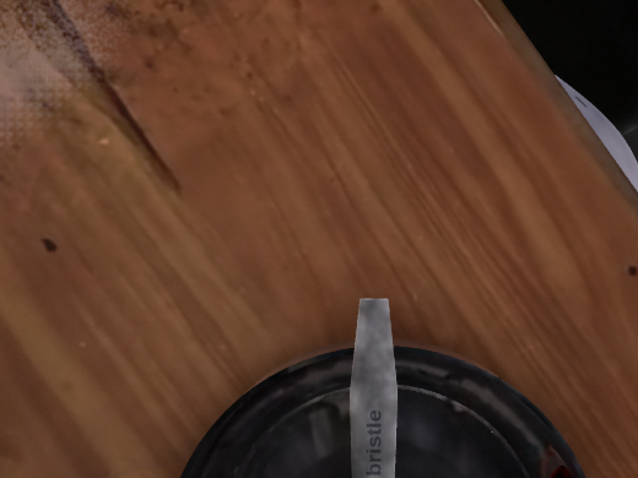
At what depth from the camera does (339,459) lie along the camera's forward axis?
0.620 ft

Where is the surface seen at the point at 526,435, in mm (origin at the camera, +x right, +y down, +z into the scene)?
(80, 76, 192)

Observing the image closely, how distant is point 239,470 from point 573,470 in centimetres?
12.1

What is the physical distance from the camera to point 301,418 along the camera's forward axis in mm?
201

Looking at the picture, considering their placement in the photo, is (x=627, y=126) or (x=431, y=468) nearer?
(x=431, y=468)

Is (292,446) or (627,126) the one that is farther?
(627,126)

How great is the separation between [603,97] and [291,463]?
338mm

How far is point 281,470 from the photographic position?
7.73 inches

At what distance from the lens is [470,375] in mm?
195

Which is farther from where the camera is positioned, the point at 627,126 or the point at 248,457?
the point at 627,126

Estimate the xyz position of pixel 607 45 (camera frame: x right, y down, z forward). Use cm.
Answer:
(18.7, -12.4, 33.9)

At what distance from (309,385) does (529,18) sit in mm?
341

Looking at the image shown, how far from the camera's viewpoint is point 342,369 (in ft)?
0.66

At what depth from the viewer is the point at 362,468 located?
0.526 feet

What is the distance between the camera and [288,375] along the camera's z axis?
20.1cm

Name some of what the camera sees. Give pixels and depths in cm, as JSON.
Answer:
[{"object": "paintbrush", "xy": [371, 358], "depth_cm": 16.2}]

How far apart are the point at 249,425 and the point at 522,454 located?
106 millimetres

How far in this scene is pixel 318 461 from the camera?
190mm
